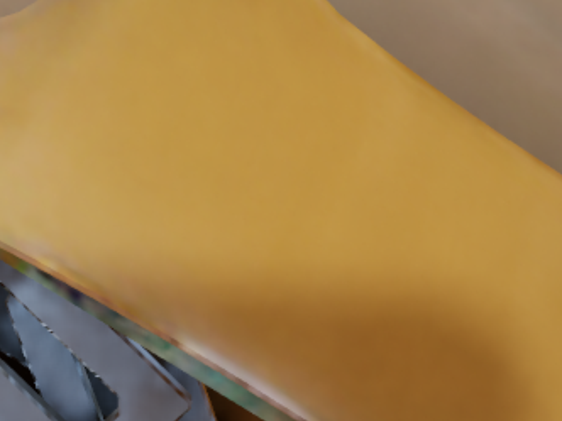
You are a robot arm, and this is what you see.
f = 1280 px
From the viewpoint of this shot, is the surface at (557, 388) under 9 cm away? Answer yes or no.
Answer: No
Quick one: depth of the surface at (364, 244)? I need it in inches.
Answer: 7.4 in
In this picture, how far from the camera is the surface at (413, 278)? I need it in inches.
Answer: 7.4 in
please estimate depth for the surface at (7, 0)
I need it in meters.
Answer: 0.245 m
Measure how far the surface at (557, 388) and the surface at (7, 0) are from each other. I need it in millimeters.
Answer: 127 mm
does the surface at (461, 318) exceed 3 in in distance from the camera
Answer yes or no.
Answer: Yes
